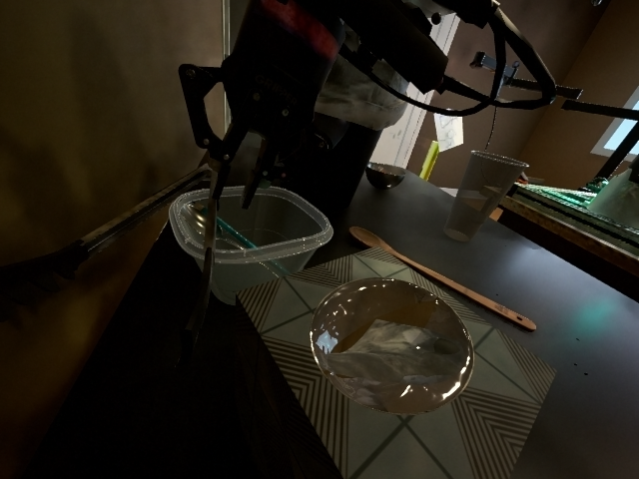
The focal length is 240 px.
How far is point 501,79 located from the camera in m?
0.14

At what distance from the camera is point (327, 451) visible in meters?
0.07

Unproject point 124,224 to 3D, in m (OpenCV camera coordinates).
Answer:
(-0.163, -0.013, 0.202)

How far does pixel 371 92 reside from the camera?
1.250 feet

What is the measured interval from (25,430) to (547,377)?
316mm

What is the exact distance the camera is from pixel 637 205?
19.84 inches

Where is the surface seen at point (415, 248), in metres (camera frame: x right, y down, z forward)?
(0.184, 0.018, 0.462)

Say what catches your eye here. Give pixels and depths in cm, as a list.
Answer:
- wooden spoon (513, 317): 33.0 cm
- small steel bowl (381, 182): 69.8 cm
- steel teaspoon (196, 220): 28.6 cm
- frosted plastic cup (477, 178): 45.1 cm

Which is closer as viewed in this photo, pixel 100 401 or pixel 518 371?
pixel 518 371

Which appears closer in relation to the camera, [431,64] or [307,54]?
[431,64]

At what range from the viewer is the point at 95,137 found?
0.23 meters

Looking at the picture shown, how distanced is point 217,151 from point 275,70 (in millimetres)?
82

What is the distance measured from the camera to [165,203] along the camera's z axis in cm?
24.9

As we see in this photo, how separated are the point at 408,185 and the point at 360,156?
0.44 meters

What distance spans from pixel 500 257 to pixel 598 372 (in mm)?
244

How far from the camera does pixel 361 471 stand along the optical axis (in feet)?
0.23

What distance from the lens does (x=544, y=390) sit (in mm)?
102

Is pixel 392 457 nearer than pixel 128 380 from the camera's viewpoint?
Yes
